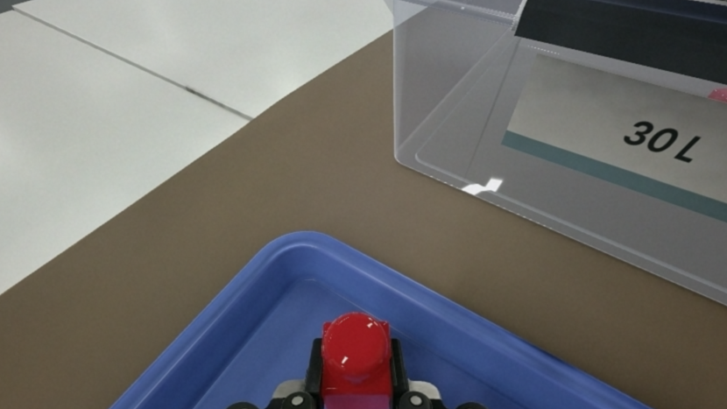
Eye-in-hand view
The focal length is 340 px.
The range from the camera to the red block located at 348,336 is 136 millimeters.
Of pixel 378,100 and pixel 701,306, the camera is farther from pixel 378,100.
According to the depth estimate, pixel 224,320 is 203 millimeters from the camera.
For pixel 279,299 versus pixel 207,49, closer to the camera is pixel 279,299.
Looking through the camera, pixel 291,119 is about 375 millimeters away.
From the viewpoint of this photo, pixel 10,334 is 227 millimeters away.
